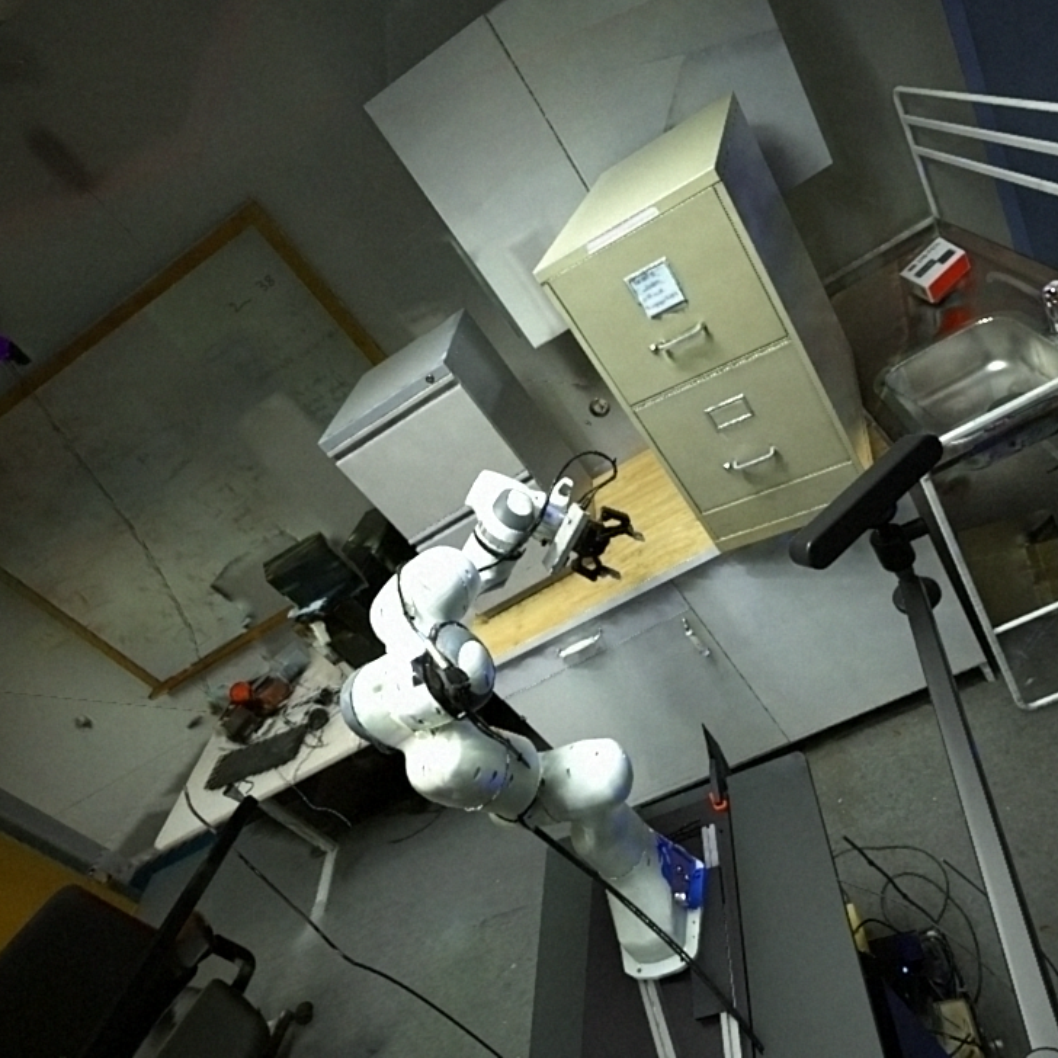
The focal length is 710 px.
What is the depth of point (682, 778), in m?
2.226
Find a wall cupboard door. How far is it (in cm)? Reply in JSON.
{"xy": [446, 137], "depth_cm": 185.0}
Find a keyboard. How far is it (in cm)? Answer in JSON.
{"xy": [246, 759], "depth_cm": 259.0}
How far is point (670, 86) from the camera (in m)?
1.828
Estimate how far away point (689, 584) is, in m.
1.819
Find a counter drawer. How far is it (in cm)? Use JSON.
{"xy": [510, 675], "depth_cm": 195.7}
